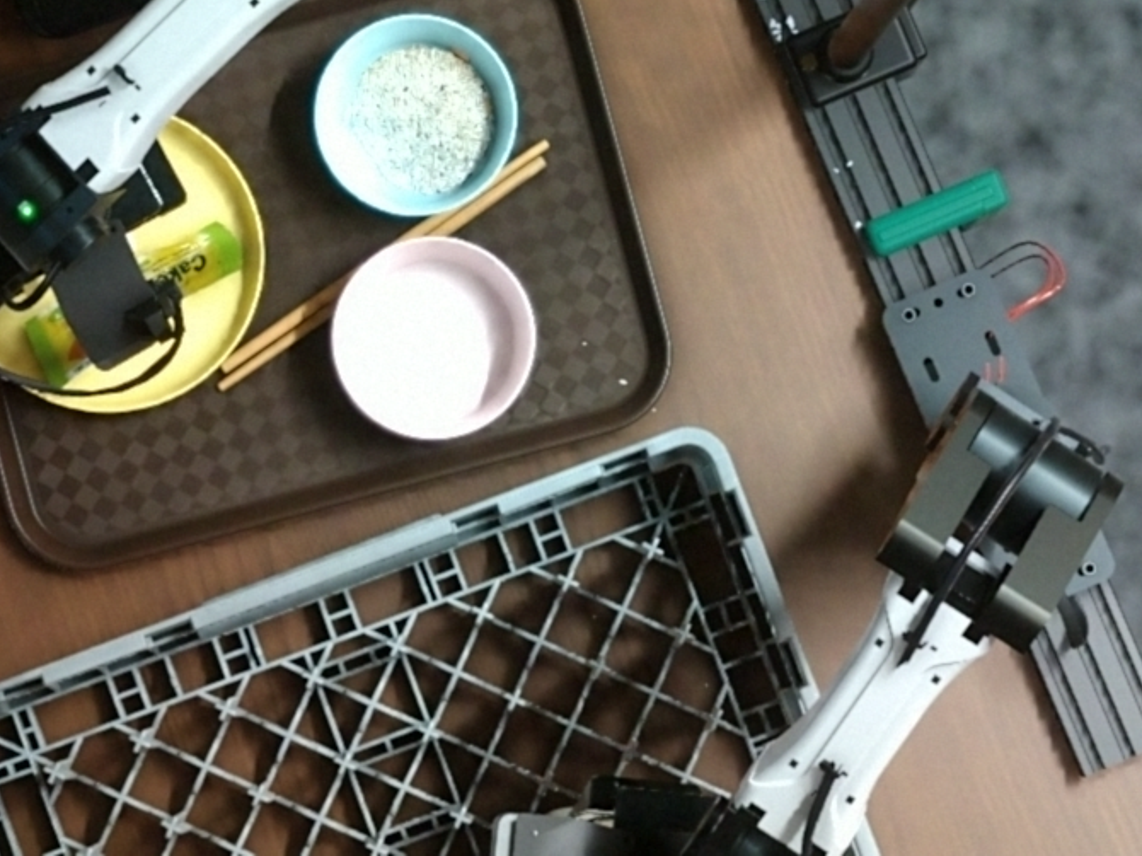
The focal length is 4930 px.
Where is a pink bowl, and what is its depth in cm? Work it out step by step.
Pixel: (437, 353)
Endpoints: (332, 337), (535, 337)
Apparent span = 535 - 332 = 203 px
Physical span ≈ 12.0 cm
Depth = focal length · physical span / apparent span = 4930 · 12.0 / 203 = 291.4 cm
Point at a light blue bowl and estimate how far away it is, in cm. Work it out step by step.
Pixel: (348, 159)
Endpoints: (315, 115), (516, 115)
Apparent span = 516 - 315 = 201 px
Physical span ≈ 11.9 cm
Depth = focal length · physical span / apparent span = 4930 · 11.9 / 201 = 291.9 cm
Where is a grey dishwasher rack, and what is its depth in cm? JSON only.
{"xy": [266, 599], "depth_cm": 285.2}
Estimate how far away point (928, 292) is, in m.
2.934
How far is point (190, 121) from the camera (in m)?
2.967
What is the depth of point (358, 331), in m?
2.955
